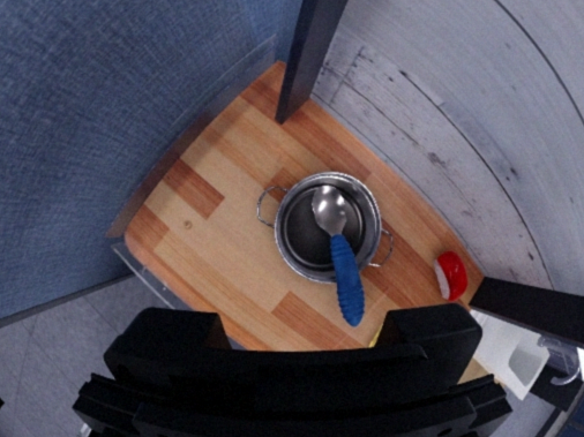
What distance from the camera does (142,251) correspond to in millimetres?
234

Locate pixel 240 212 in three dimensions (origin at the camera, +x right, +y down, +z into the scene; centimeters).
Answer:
(-5.0, -0.6, 24.7)

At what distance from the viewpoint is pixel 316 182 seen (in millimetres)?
242

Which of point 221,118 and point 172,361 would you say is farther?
point 221,118

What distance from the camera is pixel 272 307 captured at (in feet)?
0.81

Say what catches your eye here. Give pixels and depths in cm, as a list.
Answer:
- spoon [329, 204]: 25.2 cm
- silver metal pot [308, 243]: 25.1 cm

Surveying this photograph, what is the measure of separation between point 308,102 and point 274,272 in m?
0.18

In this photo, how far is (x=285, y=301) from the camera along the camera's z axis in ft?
0.81

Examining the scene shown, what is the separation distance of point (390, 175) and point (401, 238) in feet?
0.23

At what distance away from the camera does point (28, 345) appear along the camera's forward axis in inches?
27.07

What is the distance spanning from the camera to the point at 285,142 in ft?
0.83

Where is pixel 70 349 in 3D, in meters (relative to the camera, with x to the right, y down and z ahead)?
(-0.984, 0.569, 0.729)

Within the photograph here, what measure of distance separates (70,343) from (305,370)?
4.266 feet

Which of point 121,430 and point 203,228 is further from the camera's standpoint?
point 203,228

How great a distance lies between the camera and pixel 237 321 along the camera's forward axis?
0.794ft

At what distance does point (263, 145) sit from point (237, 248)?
106 mm

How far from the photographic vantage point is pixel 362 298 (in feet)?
0.69

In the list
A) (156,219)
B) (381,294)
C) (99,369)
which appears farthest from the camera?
(99,369)
